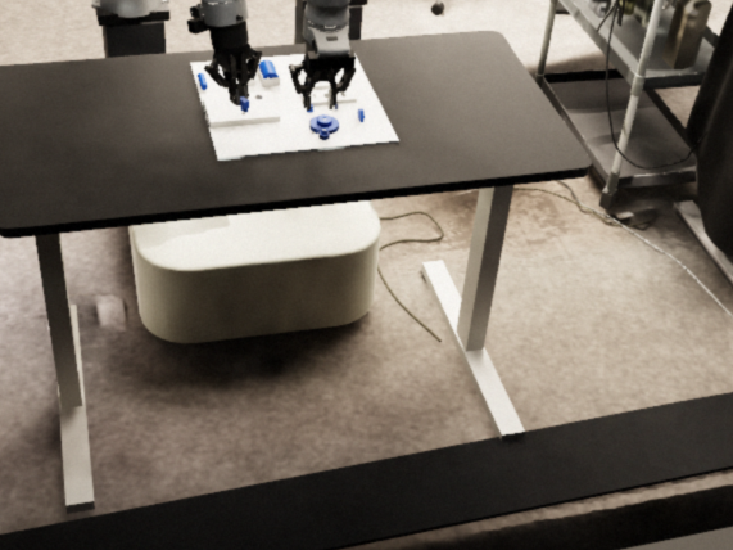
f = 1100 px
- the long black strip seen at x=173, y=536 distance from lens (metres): 2.48
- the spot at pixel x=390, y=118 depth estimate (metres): 2.38
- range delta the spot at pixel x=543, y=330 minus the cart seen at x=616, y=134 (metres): -0.62
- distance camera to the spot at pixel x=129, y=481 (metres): 2.60
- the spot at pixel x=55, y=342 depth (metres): 2.57
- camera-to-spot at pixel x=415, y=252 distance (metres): 3.31
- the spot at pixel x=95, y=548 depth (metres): 2.44
